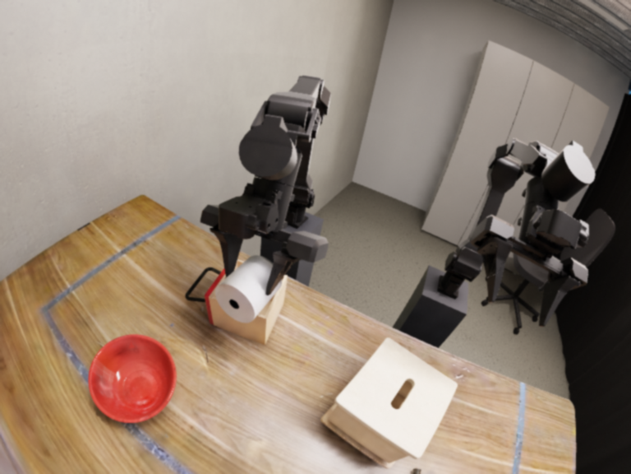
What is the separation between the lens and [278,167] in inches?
10.93

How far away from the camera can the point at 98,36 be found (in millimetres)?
434

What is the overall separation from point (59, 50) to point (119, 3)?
0.680ft

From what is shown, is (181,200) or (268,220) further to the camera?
(181,200)

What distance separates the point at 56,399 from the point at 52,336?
0.148 meters

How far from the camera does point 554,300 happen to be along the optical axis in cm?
26.7

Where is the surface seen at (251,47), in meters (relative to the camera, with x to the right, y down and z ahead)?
(-0.268, -0.796, 0.967)

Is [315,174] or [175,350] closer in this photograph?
[175,350]

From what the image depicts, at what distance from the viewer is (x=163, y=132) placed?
81.0 cm

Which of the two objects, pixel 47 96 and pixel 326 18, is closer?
pixel 47 96

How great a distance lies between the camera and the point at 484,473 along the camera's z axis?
12.43 inches

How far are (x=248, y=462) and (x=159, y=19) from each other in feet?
3.567

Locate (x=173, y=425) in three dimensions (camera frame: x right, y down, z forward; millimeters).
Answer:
(-229, 305, 338)

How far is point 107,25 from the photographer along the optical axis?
1.435 feet

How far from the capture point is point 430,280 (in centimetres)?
74.1

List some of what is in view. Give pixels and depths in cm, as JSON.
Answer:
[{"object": "red round dish", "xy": [117, 390], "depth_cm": 34.6}, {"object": "light wooden box", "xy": [364, 415], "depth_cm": 32.0}, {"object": "white paper roll", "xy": [240, 293], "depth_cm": 35.9}]

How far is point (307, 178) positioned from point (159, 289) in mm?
464

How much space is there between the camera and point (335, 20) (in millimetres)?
1397
